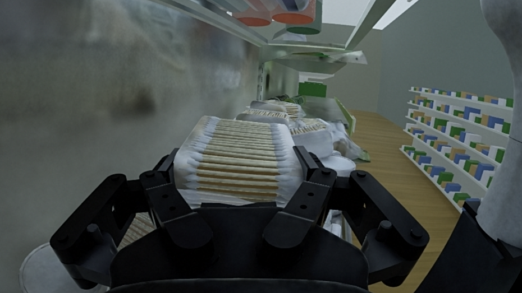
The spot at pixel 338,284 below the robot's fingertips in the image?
yes
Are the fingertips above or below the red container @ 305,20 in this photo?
below
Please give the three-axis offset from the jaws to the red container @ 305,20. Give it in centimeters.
right 10.5 centimetres; up 13.7 centimetres; forward 20.9 centimetres
